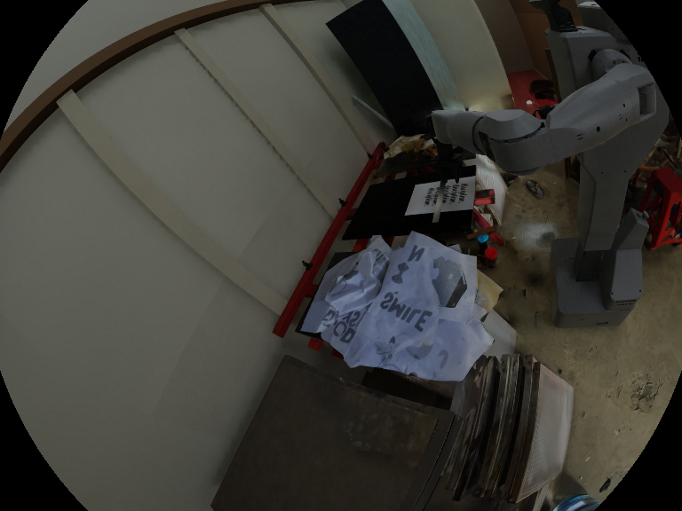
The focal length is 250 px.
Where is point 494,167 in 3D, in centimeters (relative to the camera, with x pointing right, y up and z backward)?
(129.5, 74.7, -172.8)

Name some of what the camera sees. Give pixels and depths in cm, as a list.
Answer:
- printed white sheet (432, 347): 59.1 cm
- white paper sheet (461, 196): 89.2 cm
- crumpled printed sheet (351, 285): 86.8 cm
- black rectangular board (403, 160): 133.8 cm

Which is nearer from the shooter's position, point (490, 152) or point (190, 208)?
point (490, 152)

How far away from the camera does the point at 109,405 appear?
0.487 metres

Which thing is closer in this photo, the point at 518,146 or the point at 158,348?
the point at 518,146

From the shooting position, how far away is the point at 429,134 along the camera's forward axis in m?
1.381

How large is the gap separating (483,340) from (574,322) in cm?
92.6

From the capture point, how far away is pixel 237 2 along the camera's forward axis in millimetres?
741

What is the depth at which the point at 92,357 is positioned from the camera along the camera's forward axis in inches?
18.94

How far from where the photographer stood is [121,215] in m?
0.600

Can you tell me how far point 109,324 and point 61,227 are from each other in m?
0.367

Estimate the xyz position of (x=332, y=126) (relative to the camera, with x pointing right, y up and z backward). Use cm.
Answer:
(-5.2, 80.0, -139.3)

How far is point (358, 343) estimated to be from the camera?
70.6cm

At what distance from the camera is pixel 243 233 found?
97.7 centimetres

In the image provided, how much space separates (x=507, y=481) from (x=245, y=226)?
1322mm

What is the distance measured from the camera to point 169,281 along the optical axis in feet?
2.419

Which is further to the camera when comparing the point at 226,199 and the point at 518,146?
the point at 226,199

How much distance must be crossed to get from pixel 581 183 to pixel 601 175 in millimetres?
222
